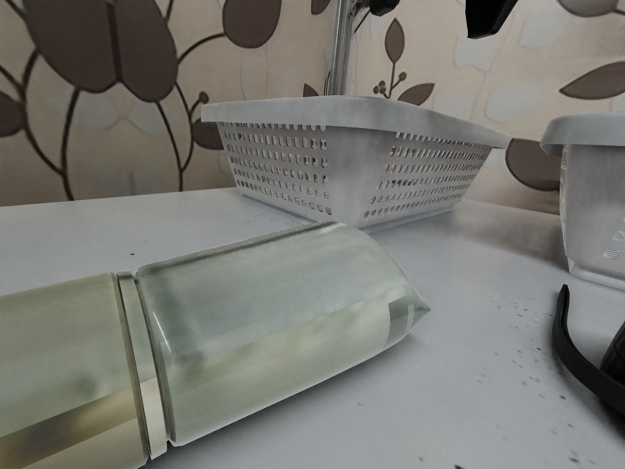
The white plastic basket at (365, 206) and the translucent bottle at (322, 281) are 155 mm apart.
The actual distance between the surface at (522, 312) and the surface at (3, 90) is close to 476 mm.
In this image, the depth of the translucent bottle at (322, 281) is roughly 71 mm.
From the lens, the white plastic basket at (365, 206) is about 216 mm away.
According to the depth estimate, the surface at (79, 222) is 213 mm from the camera.
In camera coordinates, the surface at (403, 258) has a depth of 204 mm.
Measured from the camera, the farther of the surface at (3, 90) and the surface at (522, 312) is the surface at (3, 90).
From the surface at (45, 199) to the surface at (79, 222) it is 159 mm.
